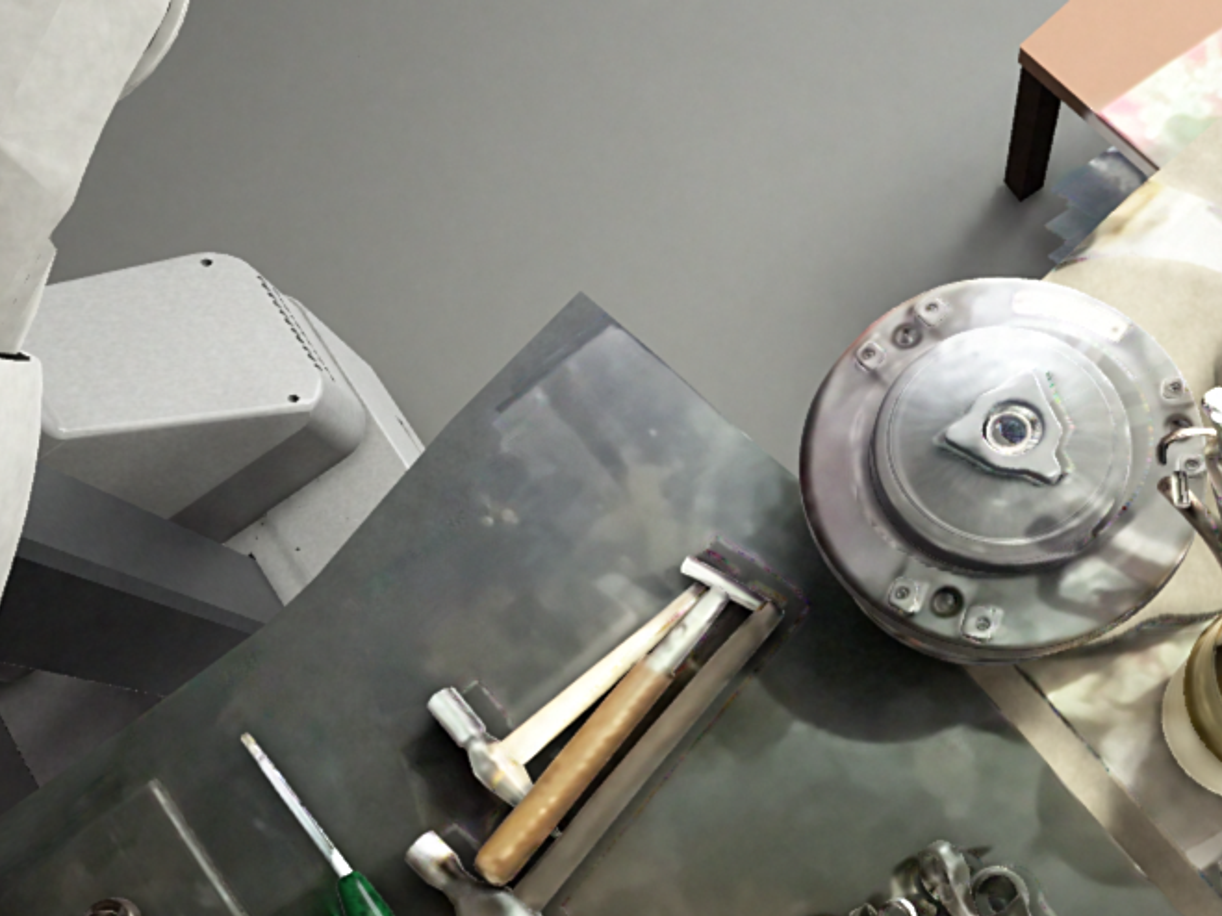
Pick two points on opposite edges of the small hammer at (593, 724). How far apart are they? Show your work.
Actual span ≈ 19.9 cm
Edges: (478, 852), (728, 576)
Apparent span = √((728 − 478)² + (852 − 576)²) = 372 px
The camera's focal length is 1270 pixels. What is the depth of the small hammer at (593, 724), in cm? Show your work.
Distance = focal length × actual span / apparent span = 1270 × 19.9 / 372 = 67.9 cm
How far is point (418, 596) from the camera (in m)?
0.734
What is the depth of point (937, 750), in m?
0.692
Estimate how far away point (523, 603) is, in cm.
72.8
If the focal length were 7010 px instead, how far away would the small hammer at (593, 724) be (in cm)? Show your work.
Distance = focal length × actual span / apparent span = 7010 × 19.9 / 372 = 375.0 cm
